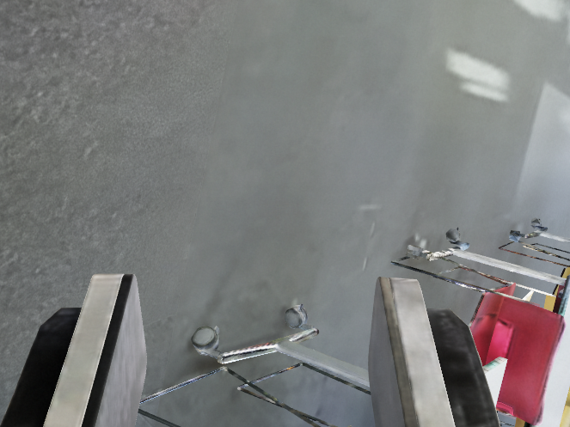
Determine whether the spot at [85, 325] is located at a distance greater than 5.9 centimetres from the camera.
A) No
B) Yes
B
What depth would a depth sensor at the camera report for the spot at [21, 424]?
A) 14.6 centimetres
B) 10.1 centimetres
B
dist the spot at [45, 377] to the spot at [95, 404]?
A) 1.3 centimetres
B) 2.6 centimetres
A
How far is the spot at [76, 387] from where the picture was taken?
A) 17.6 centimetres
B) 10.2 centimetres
B
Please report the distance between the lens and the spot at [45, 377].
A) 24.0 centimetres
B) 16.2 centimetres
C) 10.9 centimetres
C
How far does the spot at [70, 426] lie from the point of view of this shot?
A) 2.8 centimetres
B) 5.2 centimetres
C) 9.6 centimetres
C
